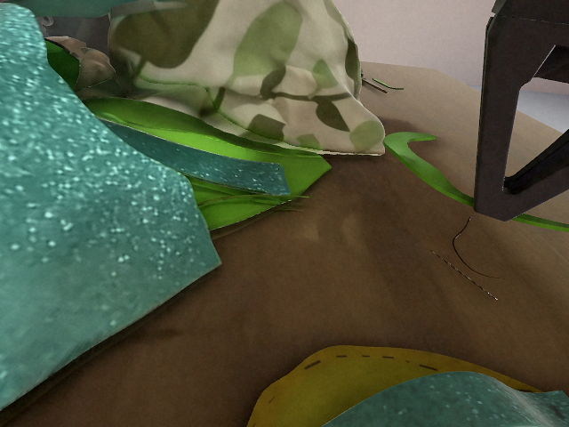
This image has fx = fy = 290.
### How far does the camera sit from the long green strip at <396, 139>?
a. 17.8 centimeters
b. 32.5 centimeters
a

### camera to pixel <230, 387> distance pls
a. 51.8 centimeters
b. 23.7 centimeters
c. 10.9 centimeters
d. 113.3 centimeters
c

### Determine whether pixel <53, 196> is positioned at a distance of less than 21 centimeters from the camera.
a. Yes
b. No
a

